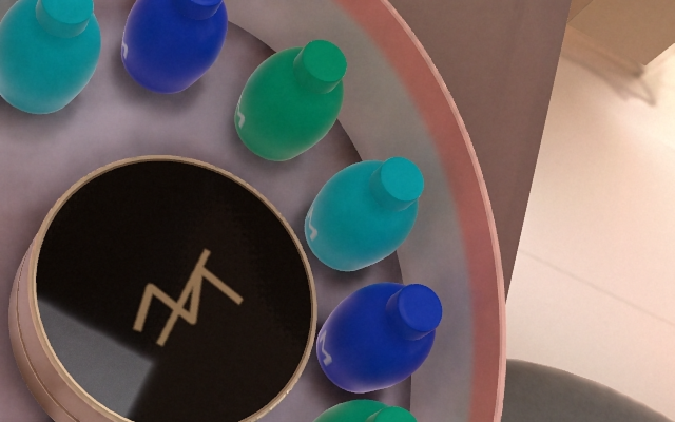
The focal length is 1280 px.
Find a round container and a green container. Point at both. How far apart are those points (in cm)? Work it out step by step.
Round container: pixel (123, 282), depth ≈ 31.0 cm
Green container: pixel (281, 84), depth ≈ 34.6 cm
Offset in the image plane ≈ 6.3 cm
Depth offset = 34.6 - 31.0 = 3.6 cm
Total distance = √(offset in the image plane² + depth offset²) = √(6.3² + 3.6²) = 7.3 cm
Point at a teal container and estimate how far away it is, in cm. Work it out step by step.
Pixel: (354, 196)
Edges: (332, 177), (400, 245)
Span in the image = √((400 - 332)² + (245 - 177)²) = 96 px
Real span ≈ 2.7 cm
Distance from the camera = focal length · real span / span in the image = 1280 · 2.7 / 96 = 36.0 cm
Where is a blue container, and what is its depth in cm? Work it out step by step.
Pixel: (360, 331)
Edges: (344, 298), (416, 370)
Span in the image = √((416 - 344)² + (370 - 298)²) = 102 px
Real span ≈ 2.7 cm
Distance from the camera = focal length · real span / span in the image = 1280 · 2.7 / 102 = 33.9 cm
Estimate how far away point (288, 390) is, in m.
0.317
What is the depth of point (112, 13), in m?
0.370
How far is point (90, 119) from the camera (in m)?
0.354
